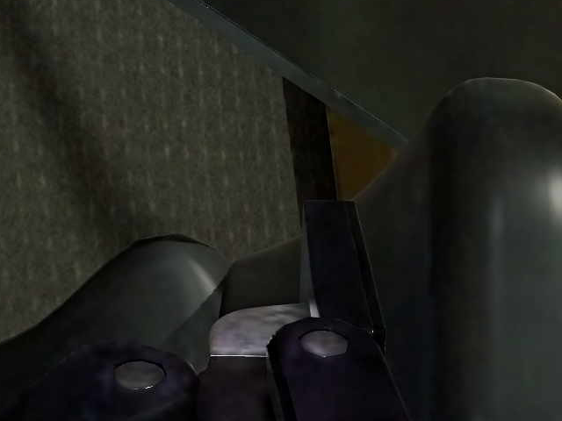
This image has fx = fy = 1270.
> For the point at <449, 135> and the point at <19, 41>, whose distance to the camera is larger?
point at <19, 41>
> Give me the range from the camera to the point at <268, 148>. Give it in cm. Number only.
133.5
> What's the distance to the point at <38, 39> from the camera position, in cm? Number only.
113.8
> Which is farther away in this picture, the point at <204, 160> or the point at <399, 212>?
point at <204, 160>
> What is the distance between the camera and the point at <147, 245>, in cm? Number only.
34.7
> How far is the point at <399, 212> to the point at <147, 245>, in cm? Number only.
19.4
